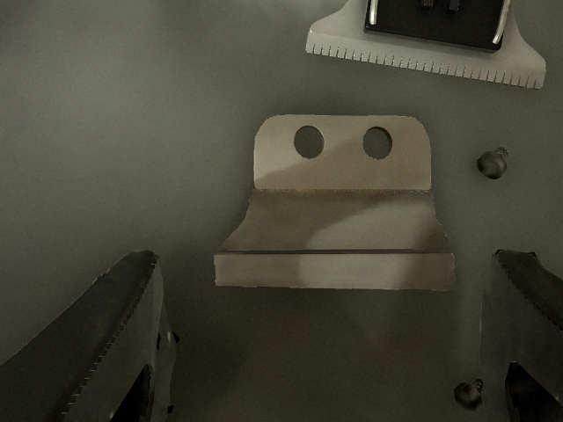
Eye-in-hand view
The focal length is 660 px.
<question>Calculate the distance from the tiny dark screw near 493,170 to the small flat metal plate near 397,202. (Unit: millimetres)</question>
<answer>Close to 15 mm.</answer>
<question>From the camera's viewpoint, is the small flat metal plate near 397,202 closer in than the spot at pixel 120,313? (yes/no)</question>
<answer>No.</answer>
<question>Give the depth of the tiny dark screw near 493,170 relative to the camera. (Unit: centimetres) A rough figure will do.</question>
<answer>I'd estimate 10 cm.</answer>
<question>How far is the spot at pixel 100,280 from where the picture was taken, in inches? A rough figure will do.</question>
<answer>It's roughly 3 in from the lens.</answer>
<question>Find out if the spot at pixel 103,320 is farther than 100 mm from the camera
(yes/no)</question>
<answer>No.</answer>
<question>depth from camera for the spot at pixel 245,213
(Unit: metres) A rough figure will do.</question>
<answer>Roughly 0.10 m.</answer>
